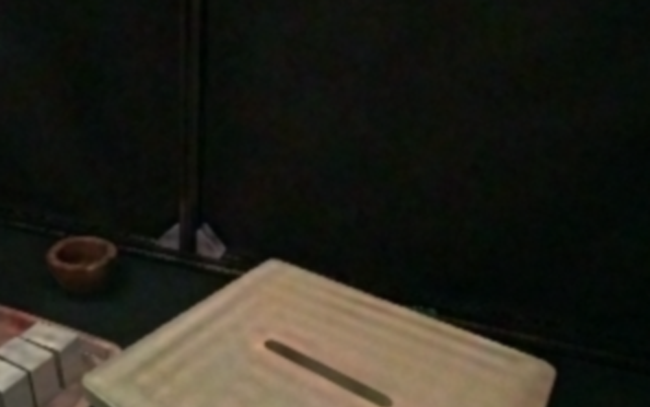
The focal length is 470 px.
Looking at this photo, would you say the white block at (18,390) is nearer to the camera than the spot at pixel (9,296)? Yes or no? yes
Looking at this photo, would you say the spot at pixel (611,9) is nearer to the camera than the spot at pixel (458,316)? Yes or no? yes
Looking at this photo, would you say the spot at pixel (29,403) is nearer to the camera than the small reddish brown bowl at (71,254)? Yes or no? yes
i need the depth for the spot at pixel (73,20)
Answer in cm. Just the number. 43.0
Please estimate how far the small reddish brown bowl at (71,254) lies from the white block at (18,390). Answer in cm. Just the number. 21.4
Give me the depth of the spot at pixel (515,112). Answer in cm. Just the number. 41.2
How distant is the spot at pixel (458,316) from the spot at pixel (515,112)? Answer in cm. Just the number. 16.9
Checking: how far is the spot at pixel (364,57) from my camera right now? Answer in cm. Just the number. 41.2
